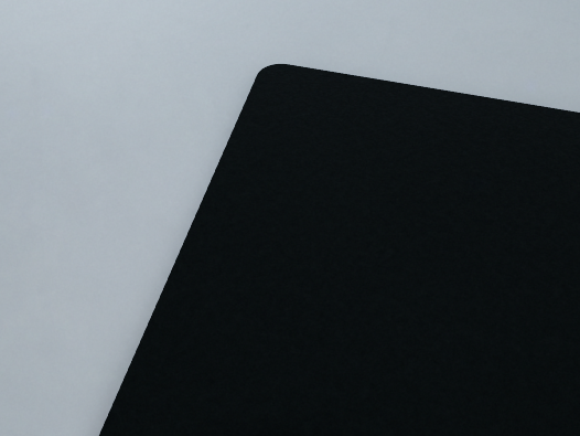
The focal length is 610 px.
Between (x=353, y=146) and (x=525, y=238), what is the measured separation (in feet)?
0.20

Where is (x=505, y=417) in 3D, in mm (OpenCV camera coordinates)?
(50, 47, 148)

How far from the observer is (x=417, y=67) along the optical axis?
0.25m

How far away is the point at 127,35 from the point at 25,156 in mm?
77

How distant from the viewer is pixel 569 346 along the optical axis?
16.4 cm

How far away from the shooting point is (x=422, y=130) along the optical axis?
218mm

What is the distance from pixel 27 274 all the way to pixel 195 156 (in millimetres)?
68

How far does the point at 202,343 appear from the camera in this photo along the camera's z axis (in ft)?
0.50

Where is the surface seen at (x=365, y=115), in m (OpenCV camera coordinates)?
(0.026, -0.035, 0.221)

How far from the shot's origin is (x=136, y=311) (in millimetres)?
160

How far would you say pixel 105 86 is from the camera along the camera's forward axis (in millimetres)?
225

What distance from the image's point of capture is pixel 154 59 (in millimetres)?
239

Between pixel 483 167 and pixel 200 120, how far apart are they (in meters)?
0.10

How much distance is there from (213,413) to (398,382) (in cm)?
4.6

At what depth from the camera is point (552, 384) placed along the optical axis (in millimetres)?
155

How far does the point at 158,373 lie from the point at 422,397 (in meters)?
0.07

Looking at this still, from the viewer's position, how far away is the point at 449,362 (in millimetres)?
157

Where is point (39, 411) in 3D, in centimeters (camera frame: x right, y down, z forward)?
(-6.1, 4.7, 13.9)
